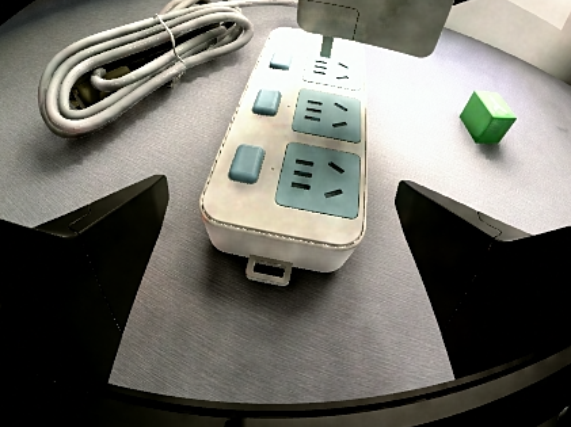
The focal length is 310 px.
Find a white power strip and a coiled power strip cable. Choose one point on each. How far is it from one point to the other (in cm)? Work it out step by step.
White power strip: at (307, 134), depth ≈ 14.5 cm
Coiled power strip cable: at (176, 44), depth ≈ 22.0 cm
Difference across the image ≈ 12.6 cm
Depth difference = 22.0 - 14.5 = 7.5 cm
Total distance = √(difference across the image² + depth difference²) = √(12.6² + 7.5²) = 14.7 cm
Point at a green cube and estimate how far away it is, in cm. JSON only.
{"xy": [486, 115], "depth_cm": 17.6}
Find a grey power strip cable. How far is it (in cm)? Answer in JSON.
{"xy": [254, 3], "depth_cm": 24.7}
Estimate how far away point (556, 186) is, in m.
0.173
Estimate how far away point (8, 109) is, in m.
0.203
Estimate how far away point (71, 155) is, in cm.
17.4
